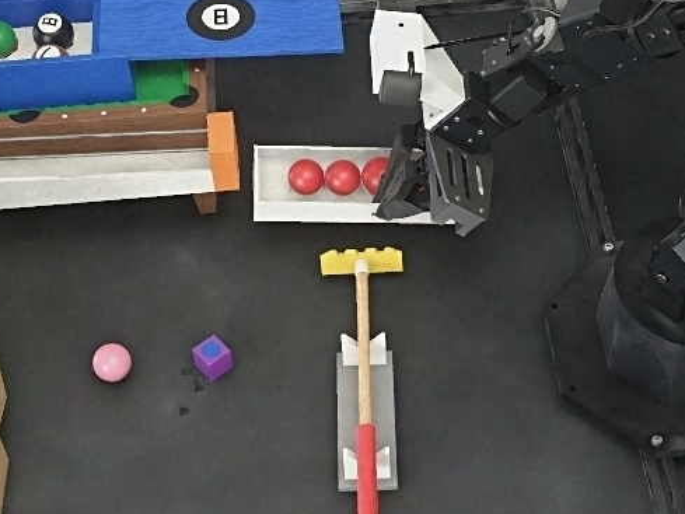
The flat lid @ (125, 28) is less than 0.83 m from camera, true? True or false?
False
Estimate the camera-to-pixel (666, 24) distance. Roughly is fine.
1.0 m
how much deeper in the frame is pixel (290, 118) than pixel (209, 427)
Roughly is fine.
0.2 m
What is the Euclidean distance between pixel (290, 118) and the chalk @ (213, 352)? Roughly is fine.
0.3 m
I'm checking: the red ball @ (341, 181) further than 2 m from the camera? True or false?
False
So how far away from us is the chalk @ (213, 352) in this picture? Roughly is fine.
1.2 m
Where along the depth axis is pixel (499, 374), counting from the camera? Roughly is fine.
1.2 m
